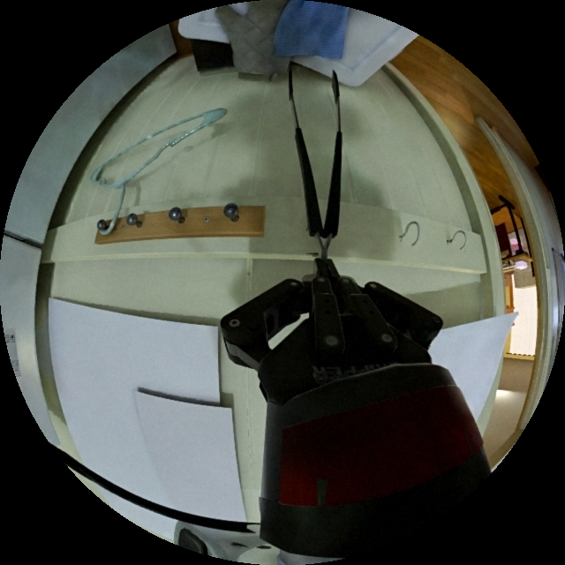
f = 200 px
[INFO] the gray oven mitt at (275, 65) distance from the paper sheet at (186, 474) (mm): 963
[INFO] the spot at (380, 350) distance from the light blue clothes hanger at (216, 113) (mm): 395
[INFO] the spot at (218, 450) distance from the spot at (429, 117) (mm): 986
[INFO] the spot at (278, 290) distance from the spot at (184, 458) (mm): 344
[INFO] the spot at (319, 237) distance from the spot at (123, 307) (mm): 328
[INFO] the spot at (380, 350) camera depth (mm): 72
